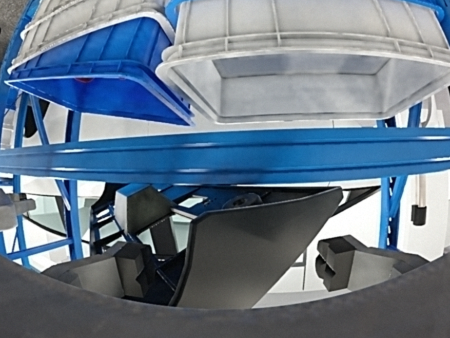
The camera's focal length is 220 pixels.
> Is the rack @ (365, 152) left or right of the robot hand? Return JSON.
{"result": "right"}
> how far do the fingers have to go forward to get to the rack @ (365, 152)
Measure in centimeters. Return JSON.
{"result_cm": 12.3}
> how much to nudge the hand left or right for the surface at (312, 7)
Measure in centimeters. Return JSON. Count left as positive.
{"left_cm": -11.3}
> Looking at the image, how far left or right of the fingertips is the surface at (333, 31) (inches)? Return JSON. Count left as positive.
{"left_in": -5.3}
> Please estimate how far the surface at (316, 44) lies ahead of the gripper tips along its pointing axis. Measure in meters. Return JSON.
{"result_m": 0.149}
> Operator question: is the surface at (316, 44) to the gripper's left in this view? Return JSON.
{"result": false}
